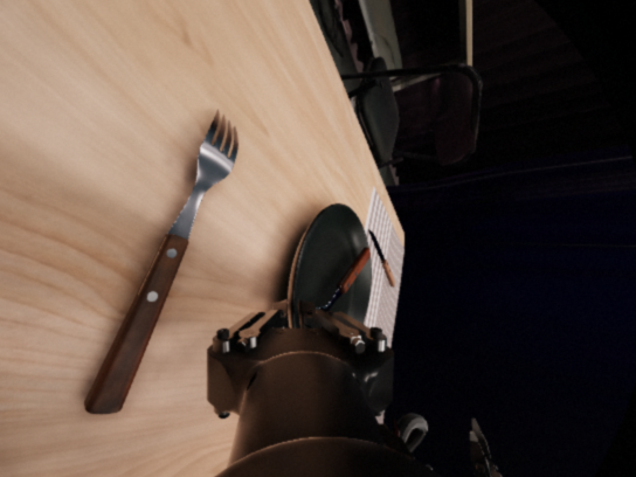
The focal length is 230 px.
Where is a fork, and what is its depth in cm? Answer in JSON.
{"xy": [344, 285], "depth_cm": 28.4}
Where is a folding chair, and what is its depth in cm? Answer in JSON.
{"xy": [377, 89], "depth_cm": 95.8}
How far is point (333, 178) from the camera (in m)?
0.34
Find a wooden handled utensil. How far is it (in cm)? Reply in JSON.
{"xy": [122, 351], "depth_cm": 12.4}
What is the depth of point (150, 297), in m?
0.13
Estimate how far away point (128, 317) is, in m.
0.13
